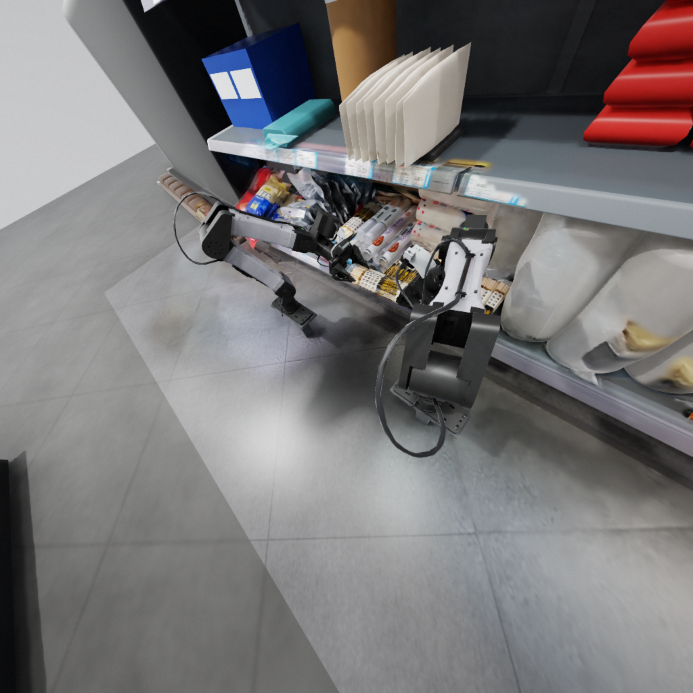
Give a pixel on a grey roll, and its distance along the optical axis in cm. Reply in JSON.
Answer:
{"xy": [388, 220], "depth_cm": 87.9}

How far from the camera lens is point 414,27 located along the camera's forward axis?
2.107 feet

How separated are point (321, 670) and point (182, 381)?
1.10m

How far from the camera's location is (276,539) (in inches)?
27.64

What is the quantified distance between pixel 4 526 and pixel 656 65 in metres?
2.19

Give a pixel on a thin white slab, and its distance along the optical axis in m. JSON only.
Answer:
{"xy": [438, 116], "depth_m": 0.466}

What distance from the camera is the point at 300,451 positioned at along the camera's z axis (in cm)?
81.8

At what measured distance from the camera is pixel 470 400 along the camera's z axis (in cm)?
27.1

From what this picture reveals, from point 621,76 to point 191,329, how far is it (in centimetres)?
161.3

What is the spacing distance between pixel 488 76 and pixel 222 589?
63.72 inches

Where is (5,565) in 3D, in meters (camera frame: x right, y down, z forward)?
(-1.222, 0.784, 0.821)

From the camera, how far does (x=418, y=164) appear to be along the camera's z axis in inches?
20.82

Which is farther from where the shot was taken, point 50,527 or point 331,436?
point 50,527

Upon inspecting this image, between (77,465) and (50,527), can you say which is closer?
(50,527)

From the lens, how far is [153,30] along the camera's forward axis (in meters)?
0.93

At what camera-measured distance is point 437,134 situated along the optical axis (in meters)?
0.49

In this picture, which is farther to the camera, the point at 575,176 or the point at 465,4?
the point at 465,4

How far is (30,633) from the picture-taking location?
71.6 cm

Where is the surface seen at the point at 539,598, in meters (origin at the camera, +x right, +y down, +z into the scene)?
(0.450, 0.588, 0.534)
